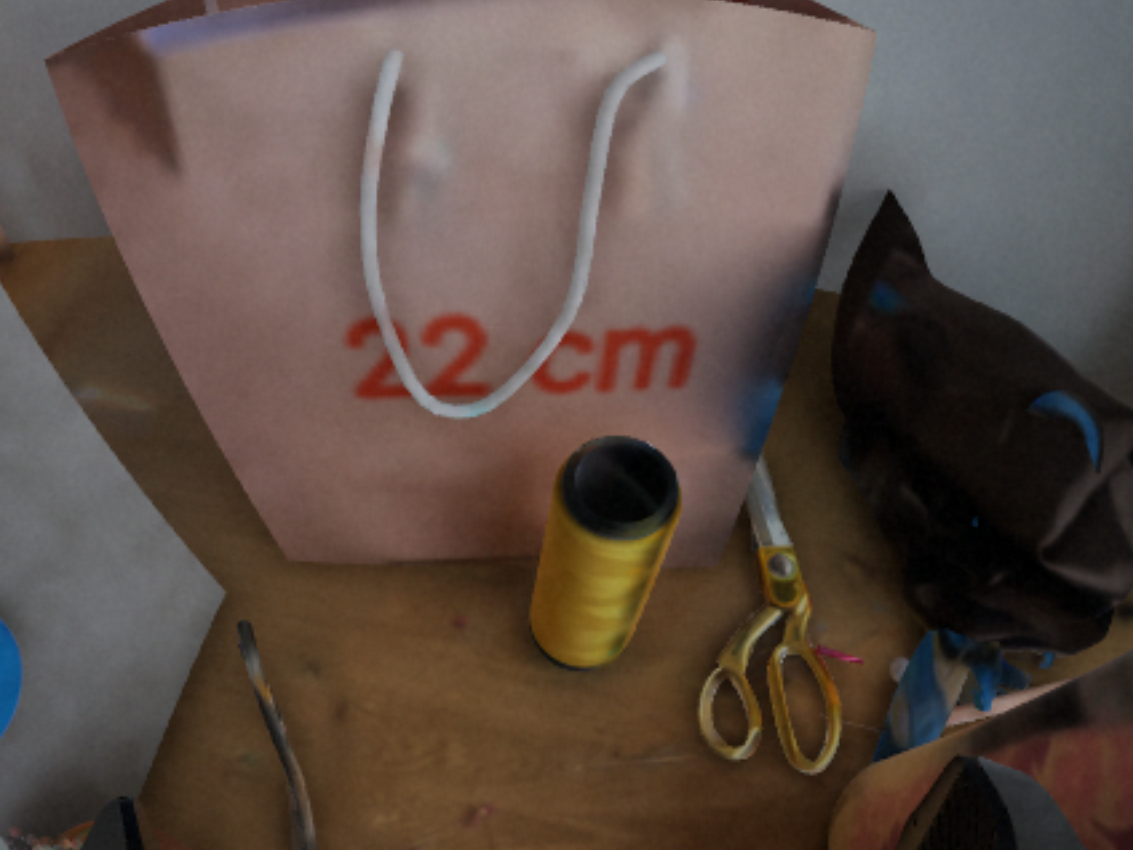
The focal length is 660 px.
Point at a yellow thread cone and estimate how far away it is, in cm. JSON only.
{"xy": [578, 605], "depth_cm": 23.9}
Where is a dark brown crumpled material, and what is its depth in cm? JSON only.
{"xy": [904, 346], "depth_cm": 33.2}
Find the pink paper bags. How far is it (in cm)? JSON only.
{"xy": [444, 284], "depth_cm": 20.0}
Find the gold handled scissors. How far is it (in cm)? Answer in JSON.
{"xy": [773, 586], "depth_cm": 31.6}
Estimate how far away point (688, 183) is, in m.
0.178
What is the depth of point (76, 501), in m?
0.193
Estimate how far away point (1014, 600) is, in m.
0.275
